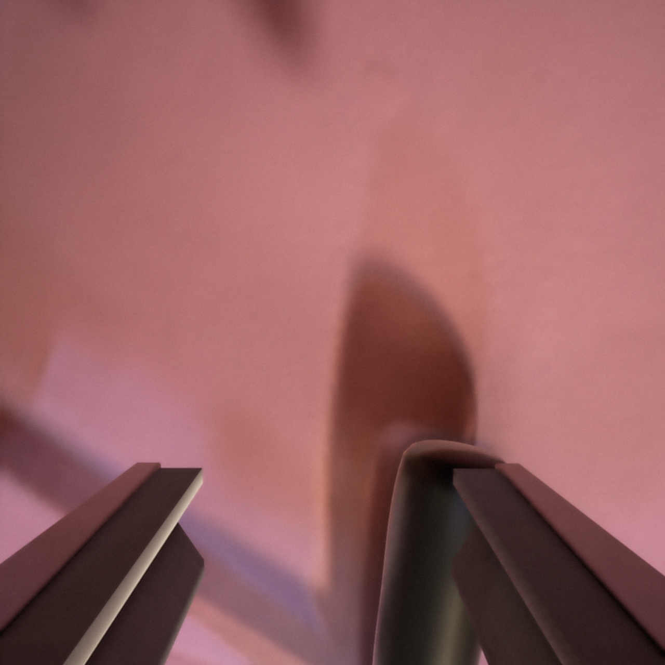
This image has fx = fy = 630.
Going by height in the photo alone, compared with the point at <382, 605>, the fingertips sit higher.
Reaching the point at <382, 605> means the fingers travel 1.4 cm right, 4.3 cm down and 5.0 cm forward.
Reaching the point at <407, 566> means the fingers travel 1.9 cm right, 2.8 cm down and 4.2 cm forward.
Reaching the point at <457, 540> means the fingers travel 3.1 cm right, 2.0 cm down and 3.7 cm forward.
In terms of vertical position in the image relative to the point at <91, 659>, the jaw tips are further up.
